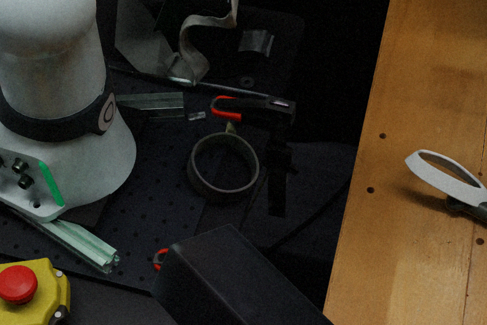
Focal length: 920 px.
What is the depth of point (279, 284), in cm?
44.8
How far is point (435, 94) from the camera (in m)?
1.135
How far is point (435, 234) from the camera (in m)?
1.019
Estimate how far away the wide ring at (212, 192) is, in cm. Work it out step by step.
Physical size ≈ 8.4 cm
Edge pixels: (199, 140), (246, 194)
Size in pixels = √((246 - 199)² + (194 - 140)²) = 72 px
Distance = focal length · physical size / size in pixels = 920 · 8.4 / 72 = 107.3 cm
